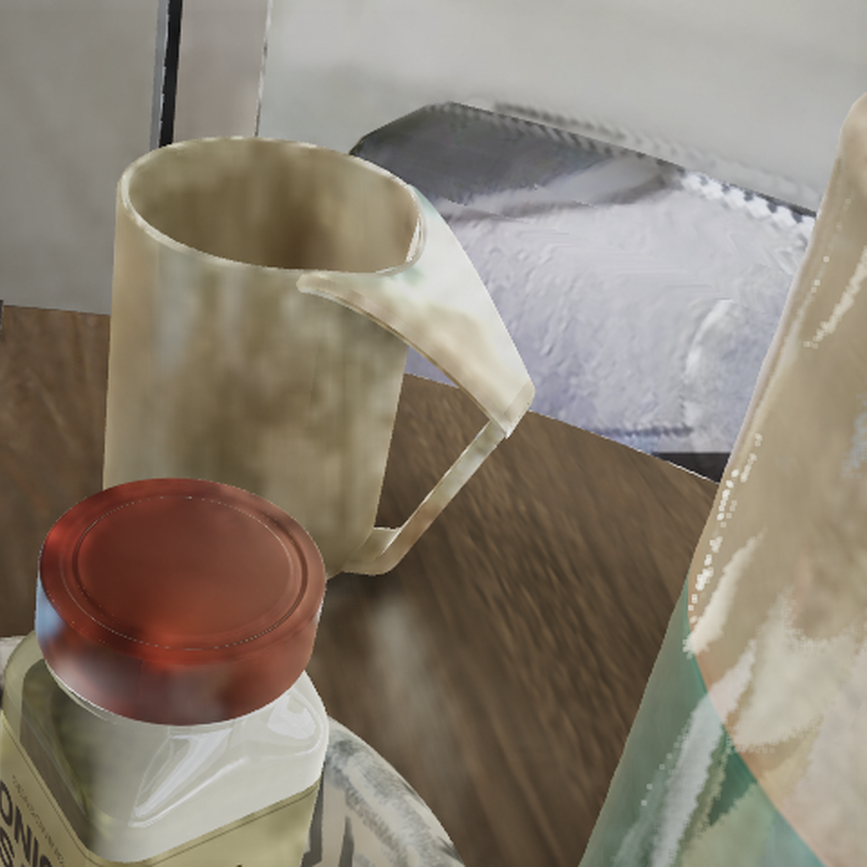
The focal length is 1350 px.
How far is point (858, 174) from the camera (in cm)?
14.5
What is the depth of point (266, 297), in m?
0.305
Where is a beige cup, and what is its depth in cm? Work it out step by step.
Location: (288, 363)
Endpoints: (110, 349), (525, 369)
Span in pixels = √((525 − 110)² + (369 − 349)²) = 415 px
Actual span ≈ 10.3 cm
Depth = focal length × actual span / span in pixels = 1350 × 10.3 / 415 = 33.5 cm
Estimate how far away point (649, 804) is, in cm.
19.1
